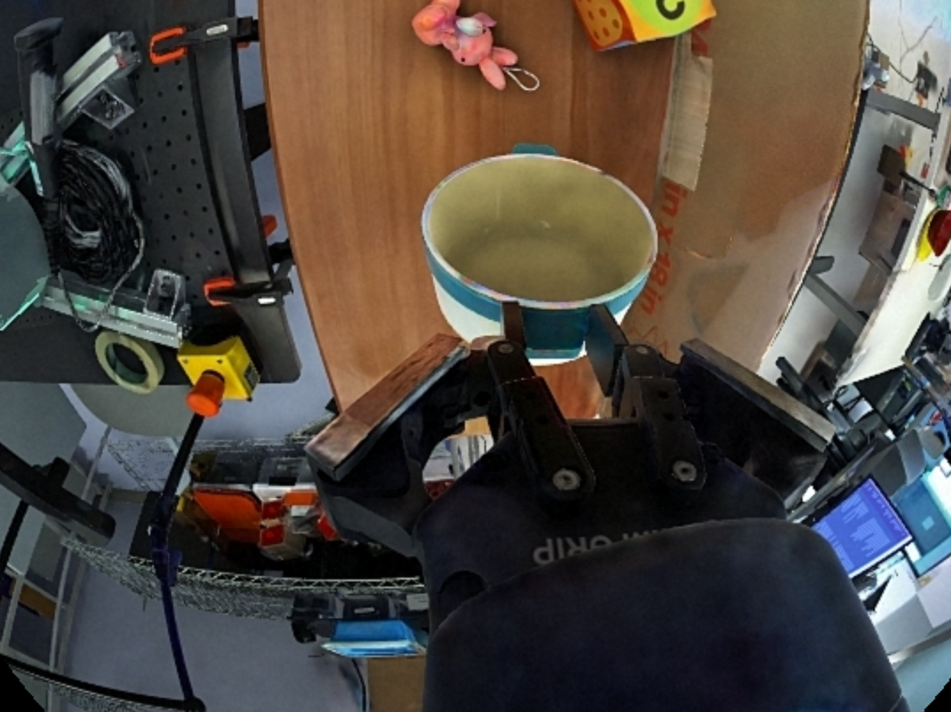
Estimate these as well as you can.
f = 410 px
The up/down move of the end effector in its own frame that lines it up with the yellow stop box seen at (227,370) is 15 cm down.
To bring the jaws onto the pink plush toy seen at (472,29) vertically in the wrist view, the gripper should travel 15 cm up.
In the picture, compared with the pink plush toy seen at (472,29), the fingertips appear lower.
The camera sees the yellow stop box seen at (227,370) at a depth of 39 cm.
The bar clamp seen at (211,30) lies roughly 34 cm from the fingertips.
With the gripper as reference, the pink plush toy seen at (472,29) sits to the left.
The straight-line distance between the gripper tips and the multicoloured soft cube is 22 cm.
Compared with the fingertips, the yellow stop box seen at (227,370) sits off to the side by 32 cm left.
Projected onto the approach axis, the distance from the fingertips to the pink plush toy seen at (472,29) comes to 14 cm.
